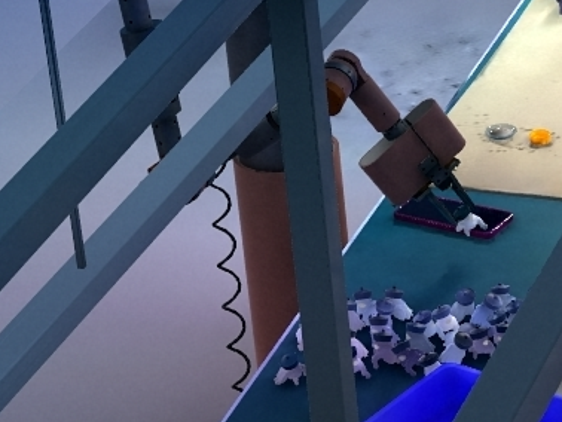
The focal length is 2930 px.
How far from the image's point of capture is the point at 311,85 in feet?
9.543

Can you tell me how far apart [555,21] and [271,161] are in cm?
67.9

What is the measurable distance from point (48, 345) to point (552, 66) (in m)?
2.099

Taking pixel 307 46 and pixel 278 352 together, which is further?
pixel 278 352

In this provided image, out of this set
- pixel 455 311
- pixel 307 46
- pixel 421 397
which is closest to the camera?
pixel 307 46

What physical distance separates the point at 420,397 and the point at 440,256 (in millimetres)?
493

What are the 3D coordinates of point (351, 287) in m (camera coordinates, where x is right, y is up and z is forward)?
(0.105, -0.113, 4.339)

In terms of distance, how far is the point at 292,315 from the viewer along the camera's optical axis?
485.4cm

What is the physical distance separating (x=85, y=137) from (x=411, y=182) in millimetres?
1889

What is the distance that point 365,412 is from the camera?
401.7 cm

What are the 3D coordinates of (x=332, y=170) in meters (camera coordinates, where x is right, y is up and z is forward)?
(0.052, 0.042, 2.984)

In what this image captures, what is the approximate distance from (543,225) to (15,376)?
1647 mm

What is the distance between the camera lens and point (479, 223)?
4.358m

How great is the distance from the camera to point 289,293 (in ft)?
15.863

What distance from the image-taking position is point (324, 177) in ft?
9.726

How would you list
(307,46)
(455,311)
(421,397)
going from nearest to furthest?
(307,46) → (421,397) → (455,311)

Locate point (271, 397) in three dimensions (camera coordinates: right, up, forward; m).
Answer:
(-0.013, -0.260, 4.077)

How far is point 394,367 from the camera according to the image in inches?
162.09

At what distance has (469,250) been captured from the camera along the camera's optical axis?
14.462 ft

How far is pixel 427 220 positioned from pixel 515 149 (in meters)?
0.281

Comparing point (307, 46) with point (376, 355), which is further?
point (376, 355)

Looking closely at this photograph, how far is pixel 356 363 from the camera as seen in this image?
13.413 feet

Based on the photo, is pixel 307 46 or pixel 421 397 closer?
pixel 307 46
